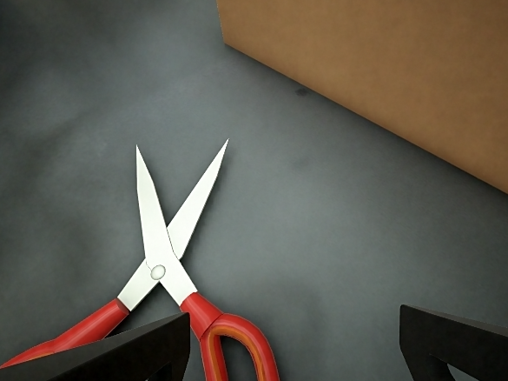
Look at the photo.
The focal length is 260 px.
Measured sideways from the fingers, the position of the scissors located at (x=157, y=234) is 2.6 inches left.
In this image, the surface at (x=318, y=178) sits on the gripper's right.
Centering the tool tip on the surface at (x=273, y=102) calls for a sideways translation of 0.3 inches left.
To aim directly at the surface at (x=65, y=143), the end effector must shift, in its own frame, up.
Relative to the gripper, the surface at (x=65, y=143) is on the left.
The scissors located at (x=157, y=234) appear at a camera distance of 5.2 inches.
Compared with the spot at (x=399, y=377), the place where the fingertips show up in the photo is higher.
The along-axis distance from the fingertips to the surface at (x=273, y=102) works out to 4.8 inches.
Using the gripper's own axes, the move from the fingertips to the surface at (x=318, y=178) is 0.8 inches right, 1.7 inches up and 3.1 inches forward.
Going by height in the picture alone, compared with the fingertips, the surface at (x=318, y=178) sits higher.
